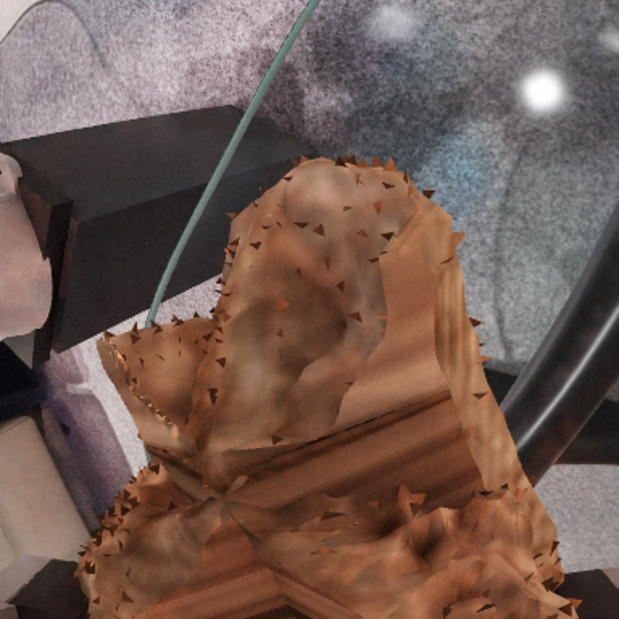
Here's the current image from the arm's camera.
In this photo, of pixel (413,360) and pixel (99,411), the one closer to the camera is pixel (413,360).
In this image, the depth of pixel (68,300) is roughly 0.52 meters.
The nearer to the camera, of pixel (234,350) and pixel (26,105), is pixel (234,350).
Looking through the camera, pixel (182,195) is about 0.58 meters away.
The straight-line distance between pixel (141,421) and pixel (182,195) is 0.53 meters.
